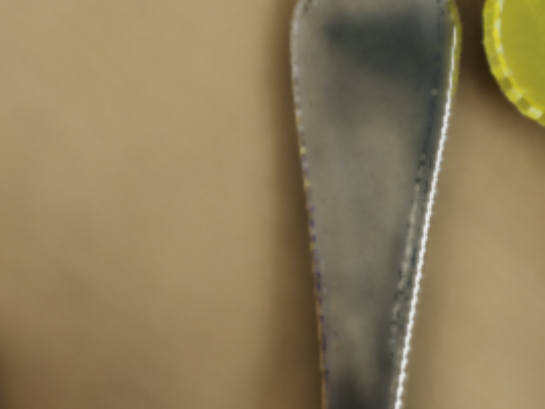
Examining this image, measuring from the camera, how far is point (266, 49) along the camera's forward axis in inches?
7.19

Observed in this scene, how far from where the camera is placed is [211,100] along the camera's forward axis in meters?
0.186

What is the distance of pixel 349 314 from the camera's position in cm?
18.1

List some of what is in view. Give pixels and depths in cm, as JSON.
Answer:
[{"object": "fork", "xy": [371, 231], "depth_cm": 17.9}]

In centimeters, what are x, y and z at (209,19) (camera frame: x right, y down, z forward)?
(-0.9, -2.8, 18.4)

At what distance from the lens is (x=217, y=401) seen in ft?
0.644

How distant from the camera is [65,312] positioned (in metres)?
0.200

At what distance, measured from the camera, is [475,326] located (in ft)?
0.602

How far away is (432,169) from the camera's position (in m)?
0.176

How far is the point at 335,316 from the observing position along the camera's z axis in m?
0.182
